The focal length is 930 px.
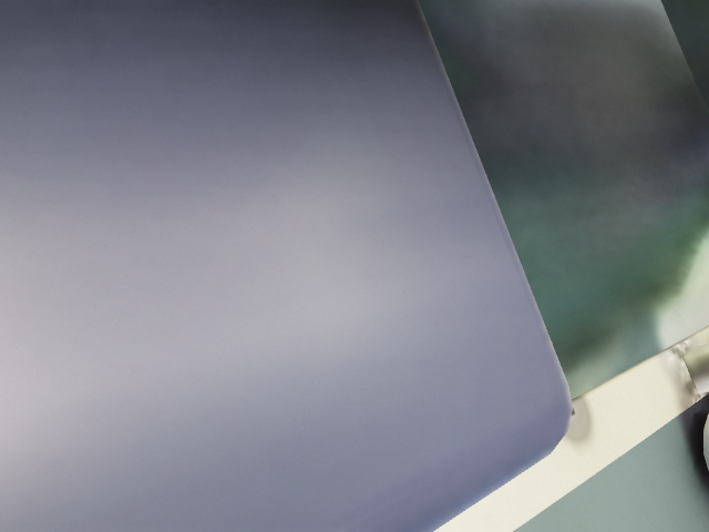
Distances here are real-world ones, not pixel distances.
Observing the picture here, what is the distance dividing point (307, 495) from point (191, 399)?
0.02m

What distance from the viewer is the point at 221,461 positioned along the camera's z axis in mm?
113

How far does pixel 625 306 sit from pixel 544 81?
0.17m

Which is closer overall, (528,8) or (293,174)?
(293,174)

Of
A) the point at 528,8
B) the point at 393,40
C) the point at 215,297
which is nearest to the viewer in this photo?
the point at 215,297

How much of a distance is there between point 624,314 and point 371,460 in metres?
0.55

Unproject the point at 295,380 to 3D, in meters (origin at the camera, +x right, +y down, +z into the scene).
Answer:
(-0.008, 0.016, 0.127)

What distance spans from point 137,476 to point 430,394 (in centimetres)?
5.7

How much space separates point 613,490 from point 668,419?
101 mm

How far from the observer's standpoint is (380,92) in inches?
6.55

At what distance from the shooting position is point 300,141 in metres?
0.14

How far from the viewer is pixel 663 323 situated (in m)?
0.69

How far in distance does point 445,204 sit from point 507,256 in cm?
1.9

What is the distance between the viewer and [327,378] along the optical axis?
0.13m

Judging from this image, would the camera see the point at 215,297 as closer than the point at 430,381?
Yes

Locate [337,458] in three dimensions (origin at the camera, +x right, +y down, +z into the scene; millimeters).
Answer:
(-2, 26, 128)

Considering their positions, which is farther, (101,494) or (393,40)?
(393,40)

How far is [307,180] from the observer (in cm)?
14.3

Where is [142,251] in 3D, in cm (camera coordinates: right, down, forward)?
(-2.6, -0.2, 11.5)

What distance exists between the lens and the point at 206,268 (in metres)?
0.12

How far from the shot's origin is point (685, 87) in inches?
35.85

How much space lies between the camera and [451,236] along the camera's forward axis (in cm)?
16.7

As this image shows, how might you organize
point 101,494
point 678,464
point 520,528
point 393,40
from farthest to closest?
point 678,464 → point 520,528 → point 393,40 → point 101,494
